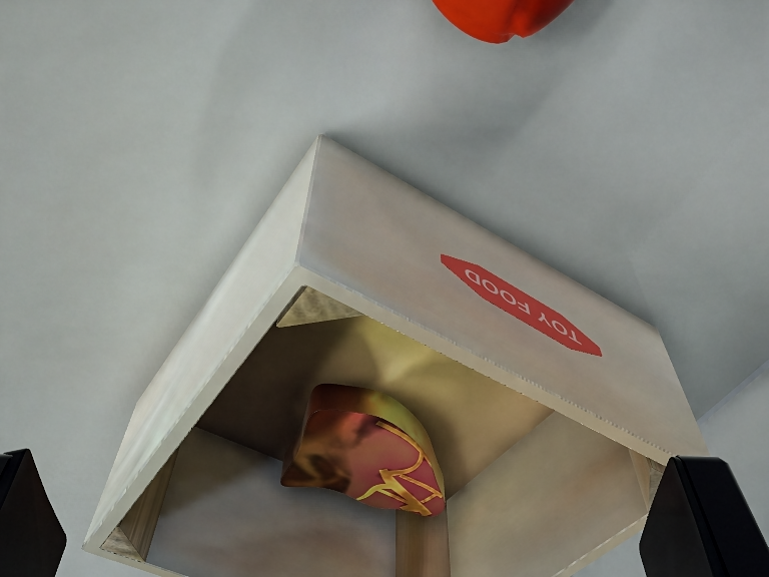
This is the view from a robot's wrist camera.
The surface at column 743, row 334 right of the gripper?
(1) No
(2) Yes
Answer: 2
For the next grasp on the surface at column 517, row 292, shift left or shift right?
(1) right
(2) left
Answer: 1
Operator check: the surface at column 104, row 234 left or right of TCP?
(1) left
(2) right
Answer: 1
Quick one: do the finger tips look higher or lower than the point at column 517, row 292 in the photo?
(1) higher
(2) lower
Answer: 2
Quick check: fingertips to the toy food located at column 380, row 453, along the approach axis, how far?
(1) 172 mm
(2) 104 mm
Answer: 2
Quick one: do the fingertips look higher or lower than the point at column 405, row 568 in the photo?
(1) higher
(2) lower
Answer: 1
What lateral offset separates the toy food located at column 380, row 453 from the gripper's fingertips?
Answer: 4 mm to the right.
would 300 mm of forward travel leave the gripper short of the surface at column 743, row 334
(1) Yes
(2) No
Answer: 2
